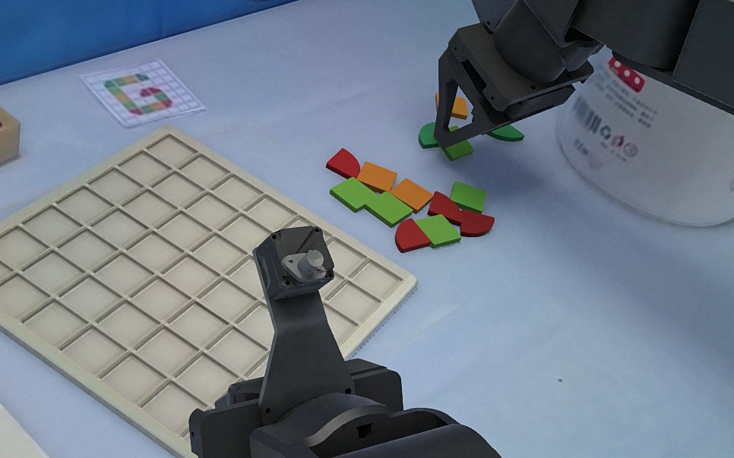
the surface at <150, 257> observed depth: 67.1 centimetres
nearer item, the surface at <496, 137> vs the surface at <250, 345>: The surface at <250, 345>
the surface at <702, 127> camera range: 79.8 centimetres
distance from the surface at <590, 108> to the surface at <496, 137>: 7.9 centimetres
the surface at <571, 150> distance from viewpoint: 88.0 centimetres
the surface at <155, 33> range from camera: 87.0 centimetres
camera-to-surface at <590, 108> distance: 85.6 centimetres
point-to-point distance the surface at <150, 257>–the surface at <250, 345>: 9.1 centimetres
